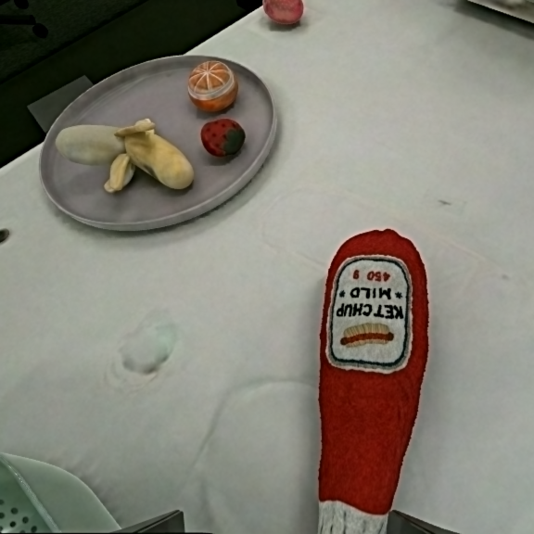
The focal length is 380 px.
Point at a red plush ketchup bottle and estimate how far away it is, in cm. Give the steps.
Pixel: (381, 341)
Edge pixels: (319, 380), (422, 382)
Apparent span = √((422 − 319)² + (382 − 380)²) = 103 px
True span ≈ 6.5 cm
Distance from the camera = focal length × true span / apparent span = 380 × 6.5 / 103 = 24.0 cm
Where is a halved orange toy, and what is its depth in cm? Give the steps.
Pixel: (212, 94)
Edge pixels: (188, 86), (238, 86)
Apparent span = 238 − 188 = 50 px
True span ≈ 5.6 cm
Distance from the camera = focal length × true span / apparent span = 380 × 5.6 / 50 = 42.6 cm
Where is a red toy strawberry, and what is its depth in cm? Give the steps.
Pixel: (217, 135)
Edge pixels: (203, 144), (244, 130)
Apparent span = √((244 − 203)² + (144 − 130)²) = 43 px
True span ≈ 4.5 cm
Distance from the camera = focal length × true span / apparent span = 380 × 4.5 / 43 = 39.8 cm
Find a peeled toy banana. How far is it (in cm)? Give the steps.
Pixel: (77, 143)
Edge pixels: (67, 160), (181, 152)
Apparent span = √((181 − 67)² + (160 − 152)²) = 114 px
True span ≈ 10.7 cm
Distance from the camera = focal length × true span / apparent span = 380 × 10.7 / 114 = 35.7 cm
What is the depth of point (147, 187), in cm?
40.9
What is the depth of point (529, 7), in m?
0.45
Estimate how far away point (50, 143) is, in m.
0.45
